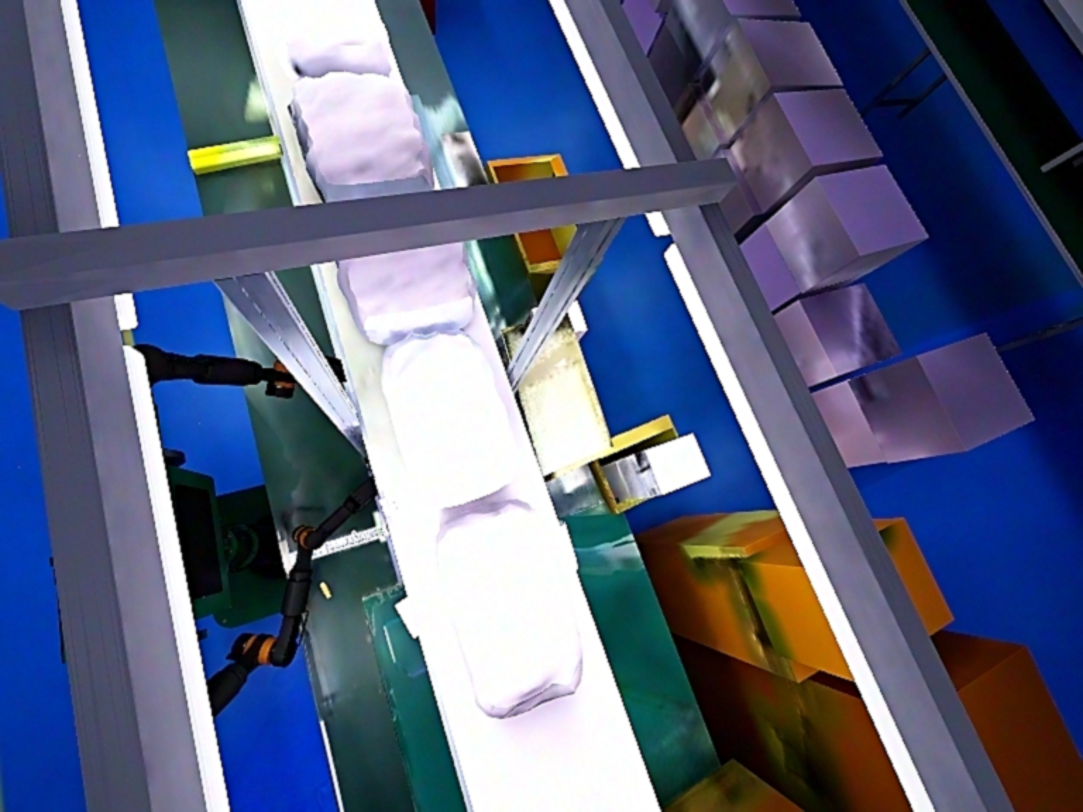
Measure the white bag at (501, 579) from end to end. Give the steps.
Real size: about 42.2 cm
Endpoints: (479, 507), (539, 704)
Size in pixels = sqrt((539 - 479)^2 + (704 - 507)^2) = 206 px
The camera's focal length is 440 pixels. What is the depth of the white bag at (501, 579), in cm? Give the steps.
Depth = focal length * real size / size in pixels = 440 * 42.2 / 206 = 90.1 cm
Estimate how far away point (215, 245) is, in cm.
39.0
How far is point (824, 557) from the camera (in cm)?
57.4
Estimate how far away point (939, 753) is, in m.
0.50
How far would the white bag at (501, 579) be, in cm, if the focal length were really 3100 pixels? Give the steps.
Depth = focal length * real size / size in pixels = 3100 * 42.2 / 206 = 635.0 cm
